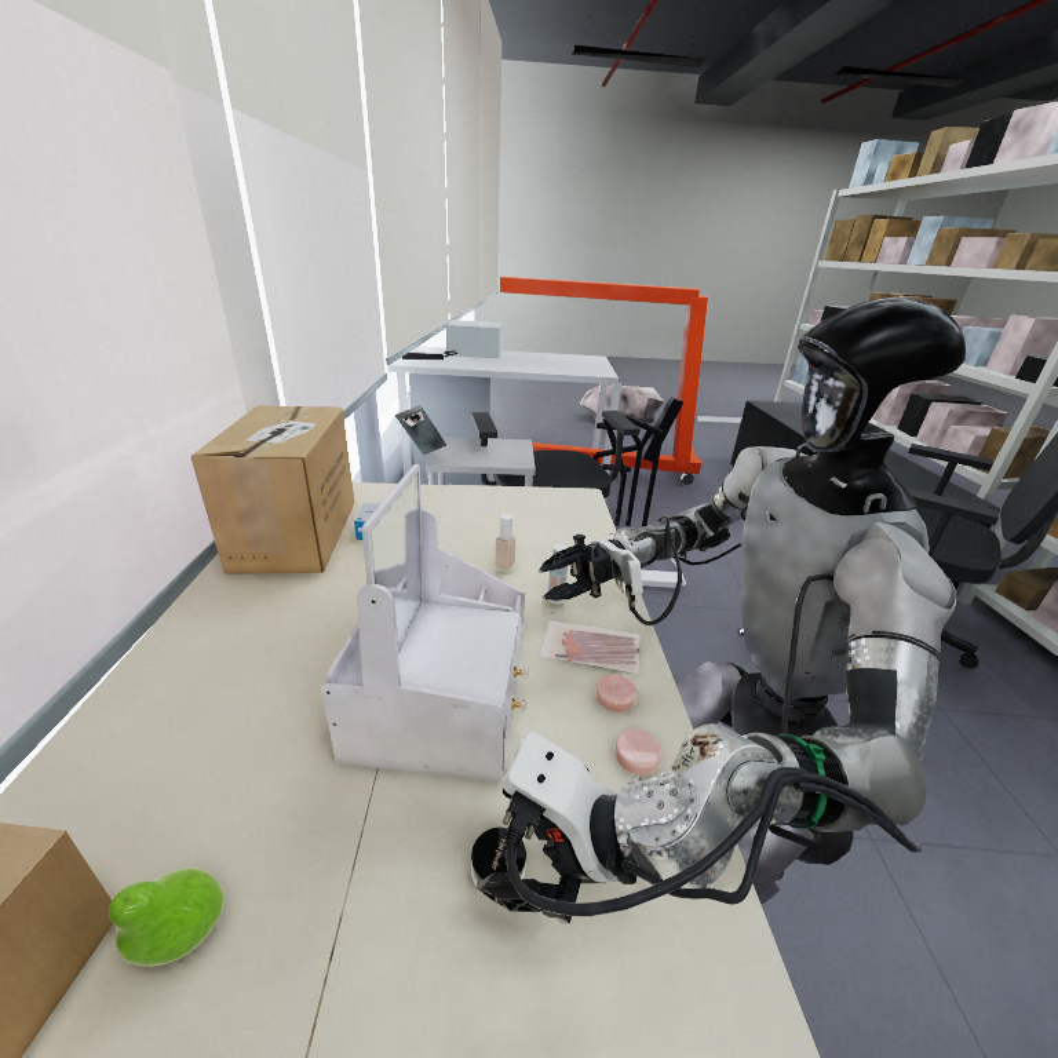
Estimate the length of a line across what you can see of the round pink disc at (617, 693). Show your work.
True size: about 5.4 cm
Edge pixels: (595, 688), (636, 698)
Size in the image = sqrt((636 - 595)^2 + (698 - 688)^2) = 42 px
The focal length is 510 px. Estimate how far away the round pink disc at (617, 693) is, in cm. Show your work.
Distance from the camera = focal length * true size / size in the image = 510 * 5.4 / 42 = 65.6 cm
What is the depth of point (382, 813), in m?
0.54
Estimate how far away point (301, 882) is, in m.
0.48
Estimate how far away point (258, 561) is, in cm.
88.8
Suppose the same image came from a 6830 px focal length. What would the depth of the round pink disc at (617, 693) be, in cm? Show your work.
Distance from the camera = focal length * true size / size in the image = 6830 * 5.4 / 42 = 878.1 cm
